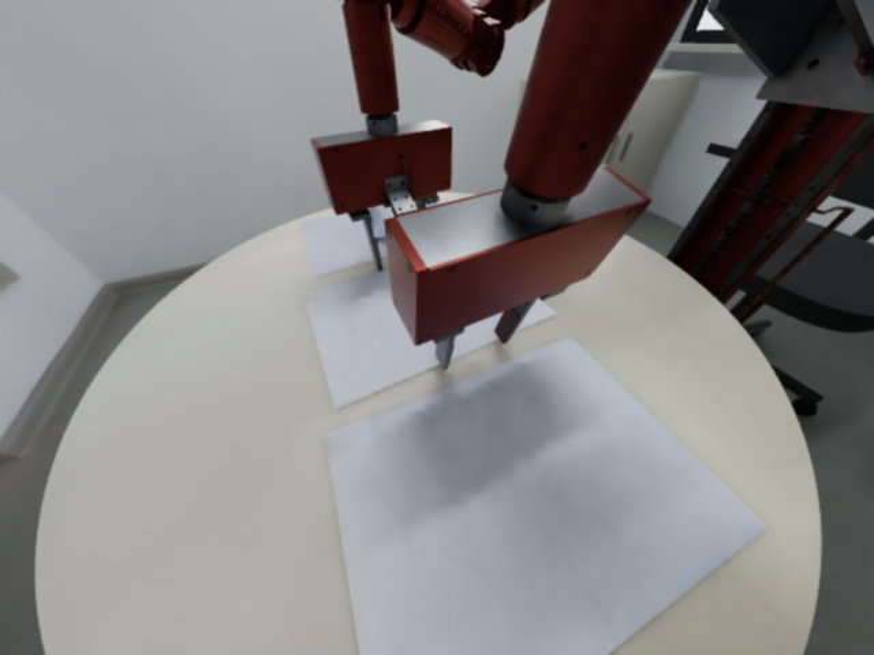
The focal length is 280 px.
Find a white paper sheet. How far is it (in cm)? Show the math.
Pixel: (456, 534)
Edges: (349, 591), (692, 453)
Size in the image = √((692 − 349)² + (591 − 453)²) = 370 px
Actual size ≈ 29.1 cm
Distance from the camera = focal length × actual size ÷ size in the image = 280 × 29.1 ÷ 370 = 22.0 cm
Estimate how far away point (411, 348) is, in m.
0.33
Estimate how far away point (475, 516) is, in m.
0.21
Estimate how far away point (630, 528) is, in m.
0.21
